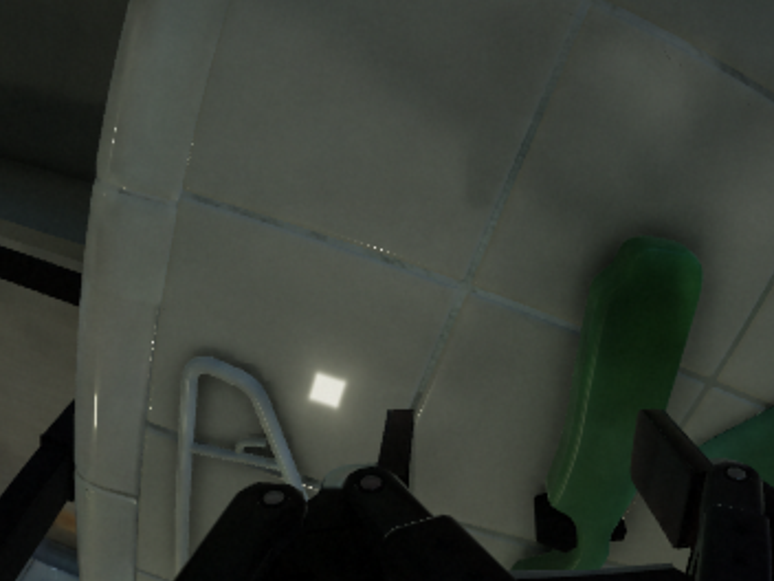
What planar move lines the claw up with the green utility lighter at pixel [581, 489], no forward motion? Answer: Right 37mm, down 53mm.
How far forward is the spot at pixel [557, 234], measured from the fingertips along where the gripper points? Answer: 60mm.
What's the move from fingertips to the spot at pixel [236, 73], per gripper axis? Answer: Left 91mm, up 106mm, forward 53mm.
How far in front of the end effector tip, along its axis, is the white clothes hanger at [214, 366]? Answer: 69mm.
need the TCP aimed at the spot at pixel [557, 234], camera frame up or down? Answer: Up.
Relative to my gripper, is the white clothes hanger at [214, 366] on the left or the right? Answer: Left.
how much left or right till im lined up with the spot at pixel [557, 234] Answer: Right 19mm.
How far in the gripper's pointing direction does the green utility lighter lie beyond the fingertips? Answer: 58mm.
